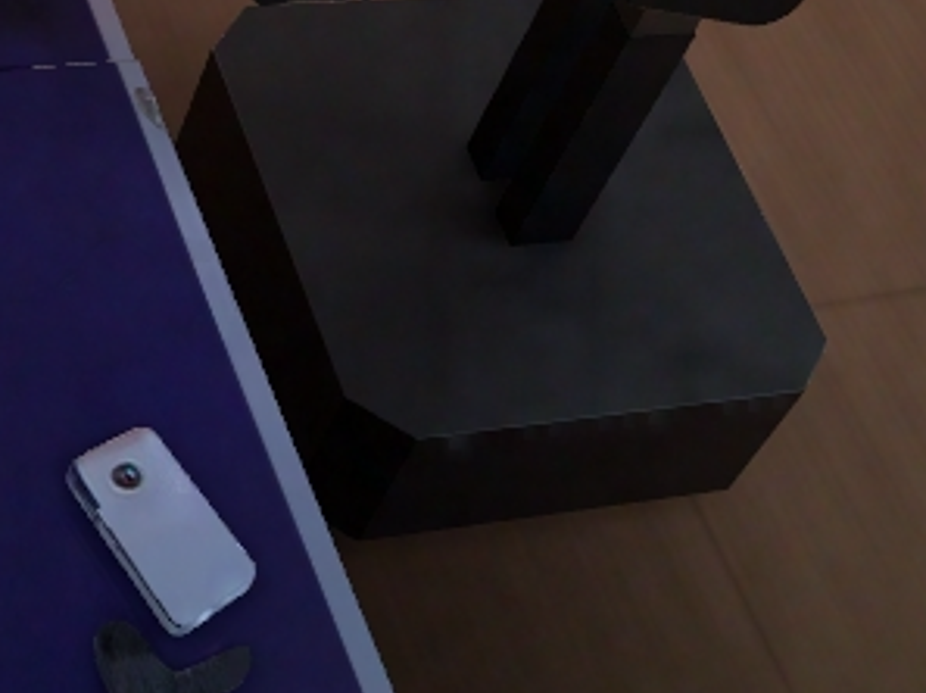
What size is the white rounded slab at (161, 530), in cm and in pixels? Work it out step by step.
Actual size ≈ 15.1 cm
Opposite edges: (101, 446), (218, 608)
Apparent size = √((218 − 101)² + (608 − 446)²) = 200 px
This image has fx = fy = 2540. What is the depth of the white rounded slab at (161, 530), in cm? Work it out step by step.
Distance = focal length × actual size / apparent size = 2540 × 15.1 / 200 = 191.8 cm
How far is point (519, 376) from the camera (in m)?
2.73
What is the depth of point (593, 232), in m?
2.88
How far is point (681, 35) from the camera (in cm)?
259.3
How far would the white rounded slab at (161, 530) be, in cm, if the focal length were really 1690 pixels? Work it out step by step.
Distance = focal length × actual size / apparent size = 1690 × 15.1 / 200 = 127.6 cm
